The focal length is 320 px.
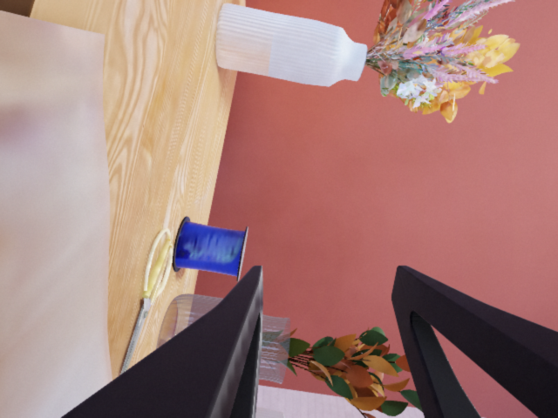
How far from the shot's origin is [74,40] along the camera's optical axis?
0.163 m

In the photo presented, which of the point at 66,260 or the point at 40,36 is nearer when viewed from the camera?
the point at 40,36

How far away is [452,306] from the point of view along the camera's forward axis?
0.072m

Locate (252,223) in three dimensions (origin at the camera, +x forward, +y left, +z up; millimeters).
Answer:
(1114, 92, -50)

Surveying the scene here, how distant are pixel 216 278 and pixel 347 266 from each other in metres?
0.498

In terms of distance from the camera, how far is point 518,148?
3.106 feet

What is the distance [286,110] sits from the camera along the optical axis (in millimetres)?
921

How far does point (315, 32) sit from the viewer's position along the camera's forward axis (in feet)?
1.647

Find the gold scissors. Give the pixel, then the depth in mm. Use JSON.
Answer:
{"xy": [156, 272], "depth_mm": 383}

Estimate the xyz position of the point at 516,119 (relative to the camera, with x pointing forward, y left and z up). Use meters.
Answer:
(0.907, -0.667, 0.251)

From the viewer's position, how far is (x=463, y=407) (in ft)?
0.261

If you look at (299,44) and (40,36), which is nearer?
(40,36)

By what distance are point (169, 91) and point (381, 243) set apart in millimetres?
955

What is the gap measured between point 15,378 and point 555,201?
133.4 cm

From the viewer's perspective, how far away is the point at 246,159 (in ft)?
3.280

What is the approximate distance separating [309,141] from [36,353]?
86.2 cm

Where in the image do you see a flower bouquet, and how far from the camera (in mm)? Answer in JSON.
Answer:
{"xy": [406, 77], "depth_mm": 517}

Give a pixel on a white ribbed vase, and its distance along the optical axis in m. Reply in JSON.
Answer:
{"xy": [311, 48], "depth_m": 0.503}

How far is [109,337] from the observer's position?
295 mm

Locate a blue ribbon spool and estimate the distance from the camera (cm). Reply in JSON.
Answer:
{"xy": [192, 243], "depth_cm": 47.6}

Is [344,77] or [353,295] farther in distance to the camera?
[353,295]
